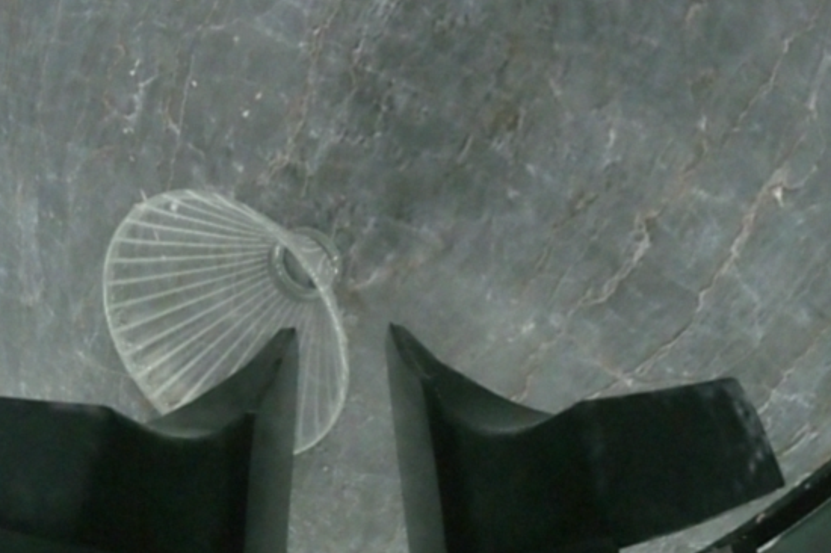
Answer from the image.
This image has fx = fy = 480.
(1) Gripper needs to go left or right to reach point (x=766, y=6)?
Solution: right
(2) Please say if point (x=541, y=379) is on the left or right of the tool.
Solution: right
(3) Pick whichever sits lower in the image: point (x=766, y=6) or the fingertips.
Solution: the fingertips
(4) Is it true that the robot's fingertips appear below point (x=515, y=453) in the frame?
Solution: no
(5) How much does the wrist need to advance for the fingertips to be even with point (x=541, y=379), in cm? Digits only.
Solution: 0.9
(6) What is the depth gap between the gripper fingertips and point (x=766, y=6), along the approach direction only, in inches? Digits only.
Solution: 2.5
